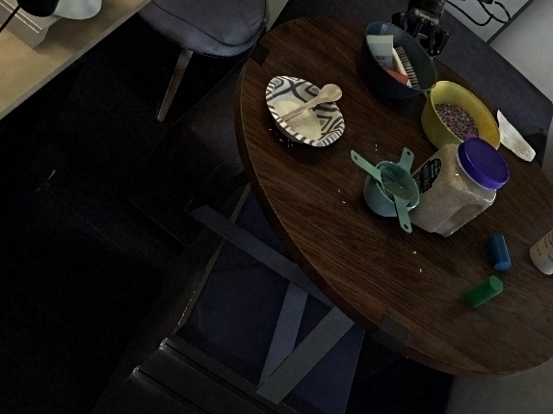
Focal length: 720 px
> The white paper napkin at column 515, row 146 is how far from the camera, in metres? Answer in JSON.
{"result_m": 1.6}
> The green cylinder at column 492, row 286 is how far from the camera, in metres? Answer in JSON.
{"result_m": 1.1}
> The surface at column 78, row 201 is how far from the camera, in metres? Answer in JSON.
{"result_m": 2.2}
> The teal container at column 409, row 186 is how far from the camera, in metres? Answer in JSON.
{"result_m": 1.2}
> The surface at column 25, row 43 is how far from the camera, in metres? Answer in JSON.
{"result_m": 1.3}
